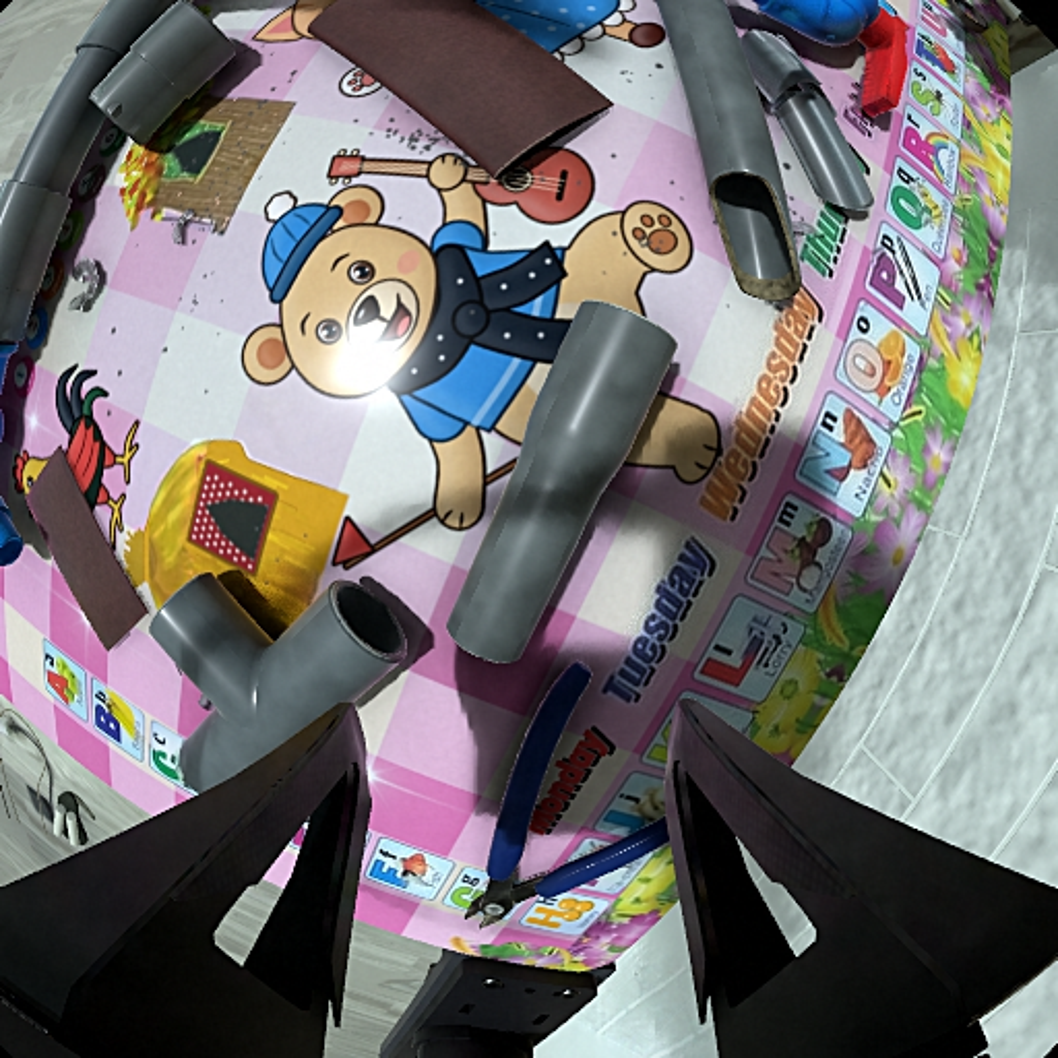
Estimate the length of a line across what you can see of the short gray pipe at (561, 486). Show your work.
Real size ≈ 2.0 cm
Edges: (514, 465), (596, 503)
Size in pixels = √((596 - 514)² + (503 - 465)²) = 90 px
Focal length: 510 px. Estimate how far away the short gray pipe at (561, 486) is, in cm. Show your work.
Depth = focal length × real size / size in pixels = 510 × 2.0 / 90 = 11.3 cm
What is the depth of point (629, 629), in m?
0.142
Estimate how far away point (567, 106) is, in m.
0.107
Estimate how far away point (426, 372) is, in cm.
12.7
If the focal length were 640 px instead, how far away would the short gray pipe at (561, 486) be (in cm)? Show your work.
Depth = focal length × real size / size in pixels = 640 × 2.0 / 90 = 14.2 cm
